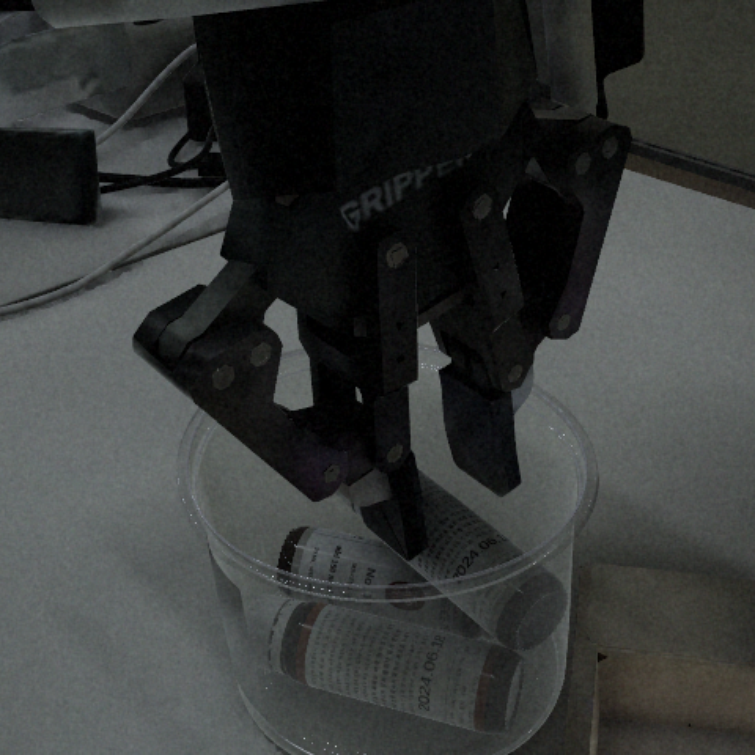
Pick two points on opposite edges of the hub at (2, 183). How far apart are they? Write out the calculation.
Actual span ≈ 5.2 cm
Opposite edges: (2, 218), (4, 127)
Apparent span = √((4 − 2)² + (218 − 127)²) = 91 px
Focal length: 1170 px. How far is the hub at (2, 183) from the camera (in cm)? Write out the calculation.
Distance from the camera = focal length × actual span / apparent span = 1170 × 5.2 / 91 = 66.9 cm
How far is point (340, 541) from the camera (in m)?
0.36
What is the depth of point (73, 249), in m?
0.63
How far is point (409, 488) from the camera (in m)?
0.31
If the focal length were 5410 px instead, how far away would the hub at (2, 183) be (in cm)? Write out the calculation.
Distance from the camera = focal length × actual span / apparent span = 5410 × 5.2 / 91 = 309.1 cm
